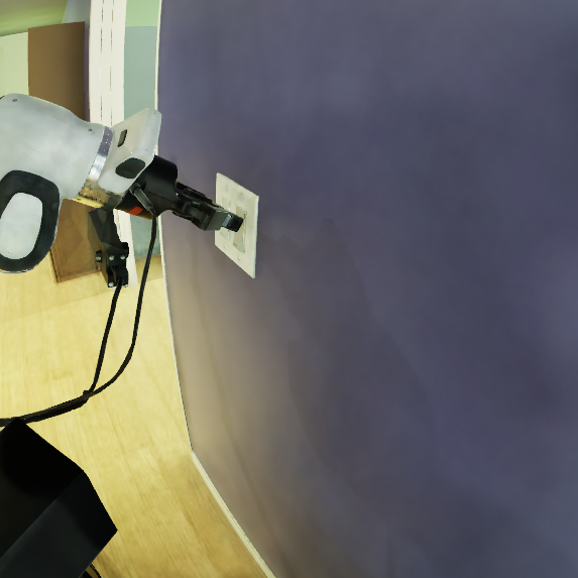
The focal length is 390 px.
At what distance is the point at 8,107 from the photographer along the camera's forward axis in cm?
27.2

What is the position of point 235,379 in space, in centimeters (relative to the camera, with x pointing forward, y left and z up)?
(76.0, 10.8, -18.0)

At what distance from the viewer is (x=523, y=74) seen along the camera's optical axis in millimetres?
191

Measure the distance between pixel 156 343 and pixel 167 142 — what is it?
1.554 m

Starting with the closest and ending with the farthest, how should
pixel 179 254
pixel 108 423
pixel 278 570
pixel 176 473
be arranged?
1. pixel 179 254
2. pixel 278 570
3. pixel 176 473
4. pixel 108 423

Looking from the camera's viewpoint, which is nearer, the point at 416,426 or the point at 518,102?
the point at 518,102

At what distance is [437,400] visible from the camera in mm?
325

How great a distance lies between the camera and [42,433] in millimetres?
1492

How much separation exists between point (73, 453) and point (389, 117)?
176.7 centimetres

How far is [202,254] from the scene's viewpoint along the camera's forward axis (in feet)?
2.436

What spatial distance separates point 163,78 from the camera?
0.734 meters

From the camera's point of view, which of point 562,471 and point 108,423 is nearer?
point 562,471

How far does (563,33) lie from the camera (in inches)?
6.21

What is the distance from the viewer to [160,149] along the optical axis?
2.748ft

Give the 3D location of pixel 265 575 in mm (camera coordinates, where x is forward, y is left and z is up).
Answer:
(1102, 94, -994)

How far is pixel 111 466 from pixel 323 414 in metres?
1.348

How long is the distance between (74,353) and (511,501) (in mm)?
2228

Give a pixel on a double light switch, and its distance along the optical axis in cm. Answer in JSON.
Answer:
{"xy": [237, 197], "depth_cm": 54.8}
